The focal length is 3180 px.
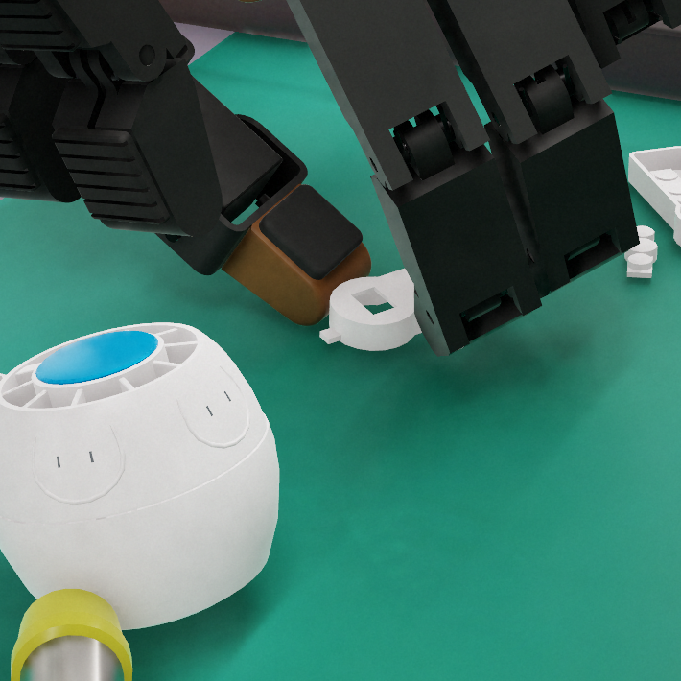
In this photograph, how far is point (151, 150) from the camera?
0.591 metres

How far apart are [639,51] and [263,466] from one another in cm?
30.9

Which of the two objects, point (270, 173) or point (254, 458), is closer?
point (254, 458)

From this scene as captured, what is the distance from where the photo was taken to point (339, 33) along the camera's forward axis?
70.3cm

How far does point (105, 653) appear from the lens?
0.630 metres

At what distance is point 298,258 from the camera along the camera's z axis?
2.590 ft

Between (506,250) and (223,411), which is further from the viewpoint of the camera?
(506,250)

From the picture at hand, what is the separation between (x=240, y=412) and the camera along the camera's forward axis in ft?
2.151

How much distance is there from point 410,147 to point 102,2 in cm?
14.8

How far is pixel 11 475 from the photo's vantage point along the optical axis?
2.131 feet

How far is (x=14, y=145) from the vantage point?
2.004 ft

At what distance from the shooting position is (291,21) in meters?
0.970

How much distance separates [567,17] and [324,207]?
11.1 centimetres

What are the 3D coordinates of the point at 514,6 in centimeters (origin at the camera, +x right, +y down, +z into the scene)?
(3.9, -7.5, 71.1)

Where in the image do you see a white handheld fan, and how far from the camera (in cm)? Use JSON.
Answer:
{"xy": [75, 493], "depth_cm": 64.2}

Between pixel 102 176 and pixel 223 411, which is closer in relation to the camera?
pixel 102 176

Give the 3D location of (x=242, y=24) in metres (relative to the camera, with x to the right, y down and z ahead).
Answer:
(-0.030, -0.097, 0.977)

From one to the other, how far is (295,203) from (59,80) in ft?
0.616
